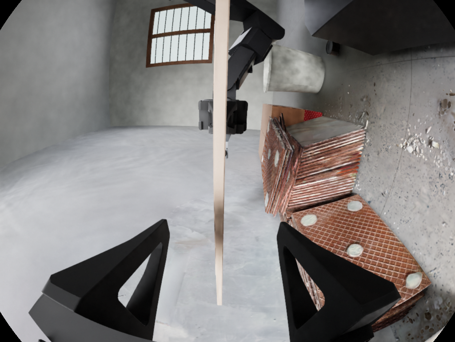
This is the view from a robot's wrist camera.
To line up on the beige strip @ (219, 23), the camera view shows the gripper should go up.
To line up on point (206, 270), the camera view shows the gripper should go down.
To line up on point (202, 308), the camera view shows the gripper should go down.
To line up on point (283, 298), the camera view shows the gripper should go down.
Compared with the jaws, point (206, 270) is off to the left.
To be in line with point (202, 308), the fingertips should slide 53 mm to the left.
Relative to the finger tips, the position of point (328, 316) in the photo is lower.
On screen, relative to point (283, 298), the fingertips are higher.
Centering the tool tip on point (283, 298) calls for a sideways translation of 138 mm to the right.
